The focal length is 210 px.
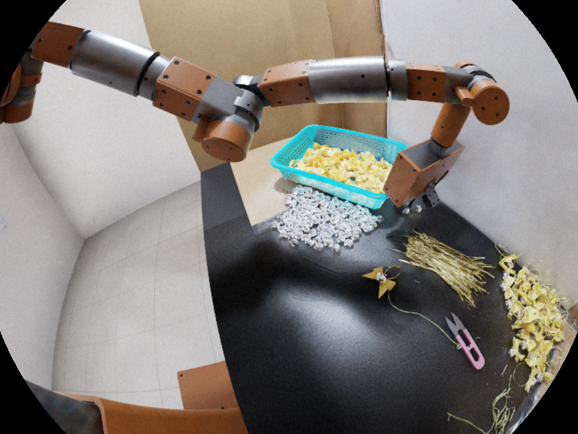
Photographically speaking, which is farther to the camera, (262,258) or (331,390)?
(262,258)

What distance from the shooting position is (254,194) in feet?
1.739

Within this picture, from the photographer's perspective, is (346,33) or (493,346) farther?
(346,33)

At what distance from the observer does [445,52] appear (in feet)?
0.749

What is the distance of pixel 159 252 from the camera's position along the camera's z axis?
152.9 cm

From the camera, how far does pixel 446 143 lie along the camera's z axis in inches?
9.35

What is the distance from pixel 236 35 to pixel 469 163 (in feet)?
2.286

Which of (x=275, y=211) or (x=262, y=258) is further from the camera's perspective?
(x=275, y=211)

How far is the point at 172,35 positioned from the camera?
0.399 meters

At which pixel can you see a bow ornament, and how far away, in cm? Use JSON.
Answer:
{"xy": [382, 279], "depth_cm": 29.9}

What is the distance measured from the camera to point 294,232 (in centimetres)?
41.4

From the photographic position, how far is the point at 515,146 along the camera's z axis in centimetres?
19.9

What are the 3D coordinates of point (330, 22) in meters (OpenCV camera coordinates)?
(0.108, -0.511, 0.393)

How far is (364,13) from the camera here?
30.8cm

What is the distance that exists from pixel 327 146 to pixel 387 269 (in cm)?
36.8

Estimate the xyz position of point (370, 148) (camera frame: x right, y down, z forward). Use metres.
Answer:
(0.211, -0.178, 0.506)

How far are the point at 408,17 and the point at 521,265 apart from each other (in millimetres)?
538

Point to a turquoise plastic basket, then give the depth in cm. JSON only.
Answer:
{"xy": [340, 142], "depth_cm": 55.5}

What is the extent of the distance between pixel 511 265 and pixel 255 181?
638 mm
